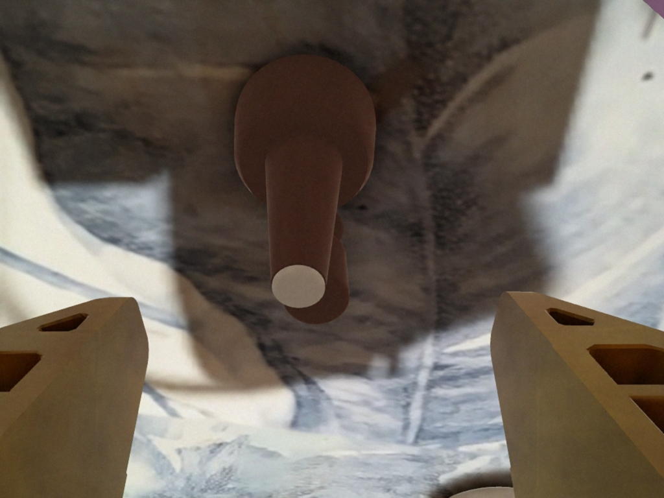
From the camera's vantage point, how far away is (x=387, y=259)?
170 millimetres

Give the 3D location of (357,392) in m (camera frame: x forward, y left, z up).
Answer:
(0.208, -0.009, -0.048)

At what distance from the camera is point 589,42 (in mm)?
132

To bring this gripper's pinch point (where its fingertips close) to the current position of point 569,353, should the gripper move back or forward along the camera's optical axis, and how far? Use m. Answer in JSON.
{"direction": "back", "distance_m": 0.027}

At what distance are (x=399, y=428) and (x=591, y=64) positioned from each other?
13.9 cm

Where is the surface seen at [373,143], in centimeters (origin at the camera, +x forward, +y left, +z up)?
(13.1, -0.9, 2.2)

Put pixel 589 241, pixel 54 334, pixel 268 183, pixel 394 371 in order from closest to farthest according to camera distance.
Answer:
1. pixel 54 334
2. pixel 268 183
3. pixel 589 241
4. pixel 394 371

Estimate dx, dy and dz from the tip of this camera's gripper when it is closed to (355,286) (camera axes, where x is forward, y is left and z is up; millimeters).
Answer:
(70, -8, 2)

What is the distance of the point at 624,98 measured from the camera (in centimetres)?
14.0

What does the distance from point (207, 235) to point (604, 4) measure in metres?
0.107

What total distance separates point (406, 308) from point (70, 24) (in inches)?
4.45

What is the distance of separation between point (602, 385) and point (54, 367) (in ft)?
0.218

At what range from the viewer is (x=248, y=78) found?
0.448 feet

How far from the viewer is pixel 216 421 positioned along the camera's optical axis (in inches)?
8.58

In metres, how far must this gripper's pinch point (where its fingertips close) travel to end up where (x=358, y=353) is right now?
0.091

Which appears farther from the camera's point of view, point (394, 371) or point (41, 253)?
point (394, 371)

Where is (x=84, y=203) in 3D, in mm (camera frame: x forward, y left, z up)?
(158, 63, 12)

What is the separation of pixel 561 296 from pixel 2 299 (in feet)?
0.530

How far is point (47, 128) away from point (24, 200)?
0.077ft

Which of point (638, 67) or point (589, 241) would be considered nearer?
point (638, 67)

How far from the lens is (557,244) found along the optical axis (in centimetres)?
16.7

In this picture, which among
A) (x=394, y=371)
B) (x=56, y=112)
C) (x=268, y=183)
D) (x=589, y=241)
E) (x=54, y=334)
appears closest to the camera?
(x=54, y=334)

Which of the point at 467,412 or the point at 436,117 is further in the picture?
the point at 467,412

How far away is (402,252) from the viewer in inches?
6.64

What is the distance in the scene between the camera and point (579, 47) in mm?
132

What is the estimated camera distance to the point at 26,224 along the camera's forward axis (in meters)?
0.162

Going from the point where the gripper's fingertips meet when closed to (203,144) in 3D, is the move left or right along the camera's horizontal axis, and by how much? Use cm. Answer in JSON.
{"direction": "left", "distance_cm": 2.9}
